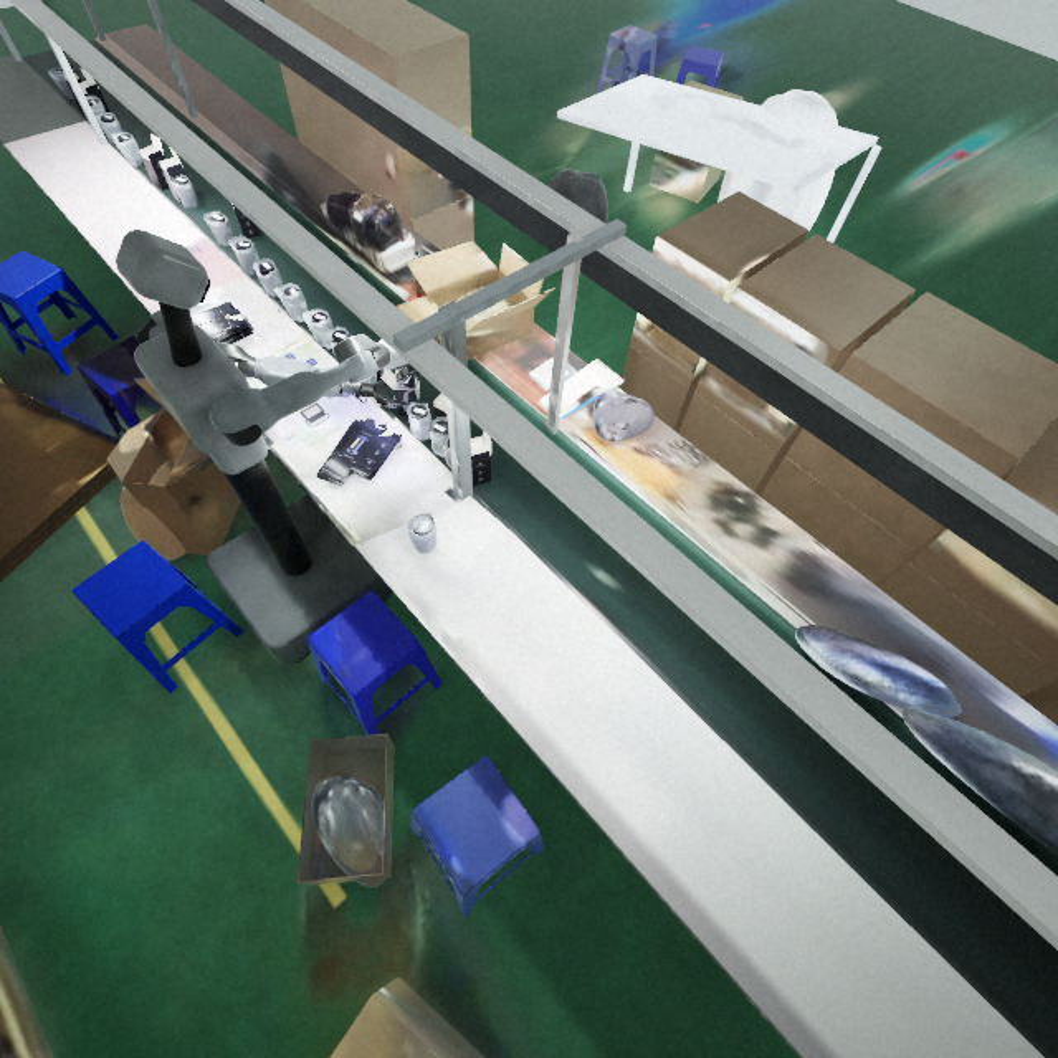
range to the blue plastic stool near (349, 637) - 2.20 m
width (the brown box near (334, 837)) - 0.31 m
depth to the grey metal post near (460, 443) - 1.89 m
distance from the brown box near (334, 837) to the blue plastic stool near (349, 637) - 0.66 m
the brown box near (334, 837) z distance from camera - 2.07 m
